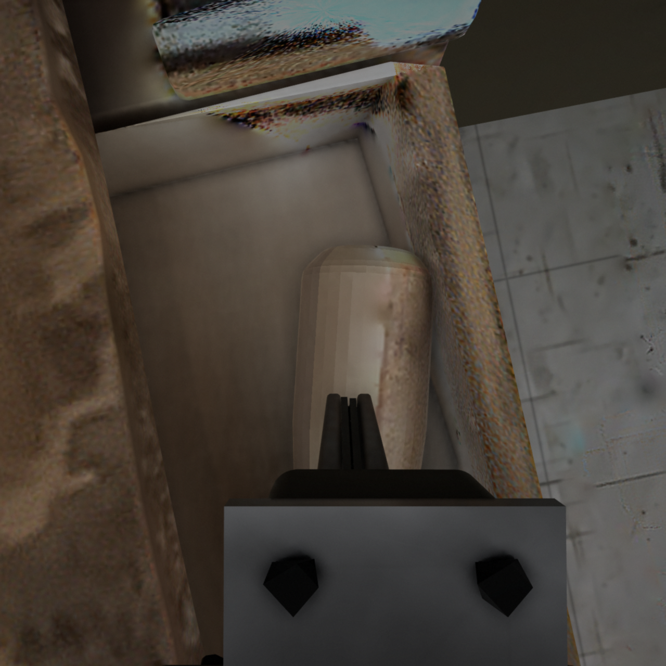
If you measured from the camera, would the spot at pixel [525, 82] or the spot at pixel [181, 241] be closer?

spot at pixel [181, 241]

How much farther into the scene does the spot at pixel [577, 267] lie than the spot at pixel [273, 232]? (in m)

0.800

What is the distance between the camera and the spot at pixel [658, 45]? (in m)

0.854

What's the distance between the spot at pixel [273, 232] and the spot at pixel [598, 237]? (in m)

1.013

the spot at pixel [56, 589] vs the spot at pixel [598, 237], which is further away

spot at pixel [598, 237]

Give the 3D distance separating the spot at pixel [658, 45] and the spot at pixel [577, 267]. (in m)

0.414

